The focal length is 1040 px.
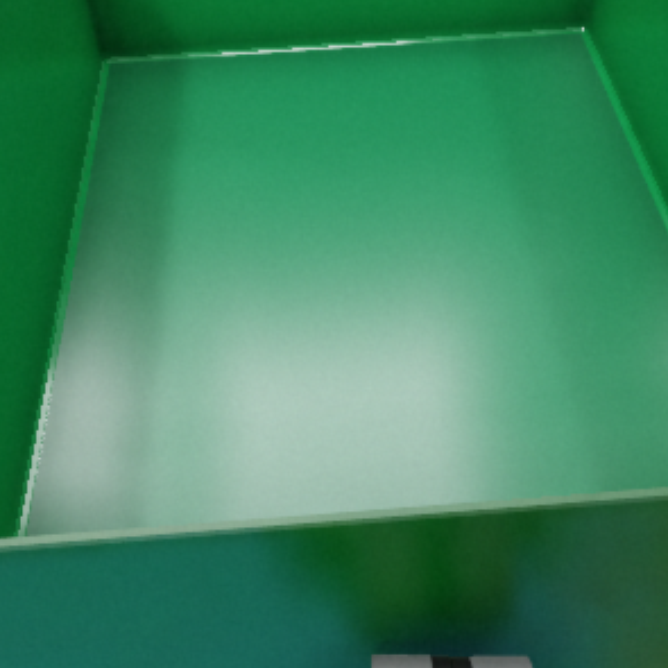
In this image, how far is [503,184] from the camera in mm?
185

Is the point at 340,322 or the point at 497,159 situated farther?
the point at 497,159

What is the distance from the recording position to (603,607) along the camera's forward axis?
89 mm

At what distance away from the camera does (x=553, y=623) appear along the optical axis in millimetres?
90

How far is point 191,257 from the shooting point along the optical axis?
0.174 metres

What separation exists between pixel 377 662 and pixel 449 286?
0.089m

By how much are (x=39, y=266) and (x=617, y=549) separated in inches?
4.14

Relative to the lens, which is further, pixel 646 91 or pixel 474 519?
pixel 646 91

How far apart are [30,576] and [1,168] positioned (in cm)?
8.1

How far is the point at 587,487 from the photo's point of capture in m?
0.133

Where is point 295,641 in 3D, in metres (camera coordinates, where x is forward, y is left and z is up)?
(0.090, 0.003, -0.027)

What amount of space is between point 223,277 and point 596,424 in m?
0.064

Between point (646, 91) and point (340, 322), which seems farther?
point (646, 91)

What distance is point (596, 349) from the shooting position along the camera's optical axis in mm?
153

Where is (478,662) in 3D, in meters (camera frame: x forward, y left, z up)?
(0.085, -0.012, -0.027)

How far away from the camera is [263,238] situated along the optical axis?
6.94 inches

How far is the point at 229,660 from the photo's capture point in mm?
91

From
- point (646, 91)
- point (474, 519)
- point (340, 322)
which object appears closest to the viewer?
point (474, 519)

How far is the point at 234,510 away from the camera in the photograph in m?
0.133

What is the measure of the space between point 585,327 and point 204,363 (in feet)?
0.187

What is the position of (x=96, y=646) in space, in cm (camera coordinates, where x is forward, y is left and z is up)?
(8.8, 2.1, -2.7)

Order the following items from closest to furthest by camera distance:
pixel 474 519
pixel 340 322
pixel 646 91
pixel 474 519 < pixel 340 322 < pixel 646 91

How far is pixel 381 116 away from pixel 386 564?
0.444ft
